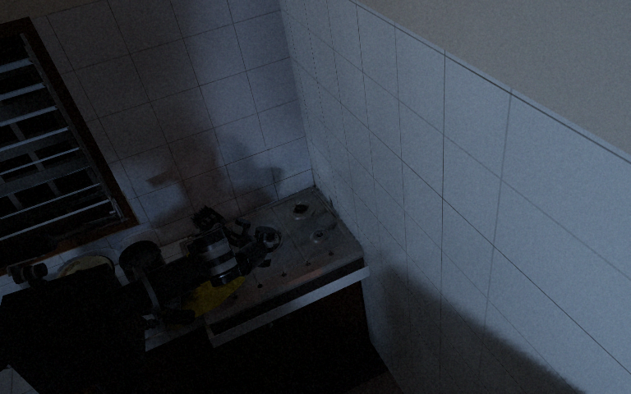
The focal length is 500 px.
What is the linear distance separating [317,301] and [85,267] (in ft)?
3.441

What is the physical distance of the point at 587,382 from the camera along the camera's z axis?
1046 mm

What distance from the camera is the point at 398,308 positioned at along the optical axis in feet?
6.858

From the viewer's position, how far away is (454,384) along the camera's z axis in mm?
1806

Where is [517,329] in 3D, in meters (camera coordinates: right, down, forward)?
(0.495, 0.326, 1.233)

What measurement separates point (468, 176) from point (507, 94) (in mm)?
278

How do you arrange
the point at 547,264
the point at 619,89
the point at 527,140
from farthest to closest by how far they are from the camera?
the point at 547,264, the point at 527,140, the point at 619,89

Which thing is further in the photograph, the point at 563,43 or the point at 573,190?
the point at 573,190

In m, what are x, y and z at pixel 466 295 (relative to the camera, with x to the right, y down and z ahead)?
(0.429, 0.279, 1.427)

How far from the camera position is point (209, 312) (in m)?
2.069

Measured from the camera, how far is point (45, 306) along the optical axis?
1303mm

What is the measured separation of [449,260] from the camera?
1446 mm

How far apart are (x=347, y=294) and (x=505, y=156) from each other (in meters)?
1.598

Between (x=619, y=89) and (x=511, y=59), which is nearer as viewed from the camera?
(x=619, y=89)

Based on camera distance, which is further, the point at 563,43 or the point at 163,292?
the point at 163,292

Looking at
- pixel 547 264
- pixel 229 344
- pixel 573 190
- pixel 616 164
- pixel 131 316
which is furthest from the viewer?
pixel 229 344

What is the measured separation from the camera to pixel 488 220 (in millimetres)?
1161

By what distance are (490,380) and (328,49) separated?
3.826 feet

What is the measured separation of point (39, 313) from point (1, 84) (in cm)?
112.6

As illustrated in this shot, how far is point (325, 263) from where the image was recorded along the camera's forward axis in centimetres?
217.2

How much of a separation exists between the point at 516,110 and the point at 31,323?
1.244m

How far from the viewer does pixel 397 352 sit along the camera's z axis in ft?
7.806

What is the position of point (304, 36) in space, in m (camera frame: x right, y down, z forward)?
(-0.041, -0.597, 1.867)
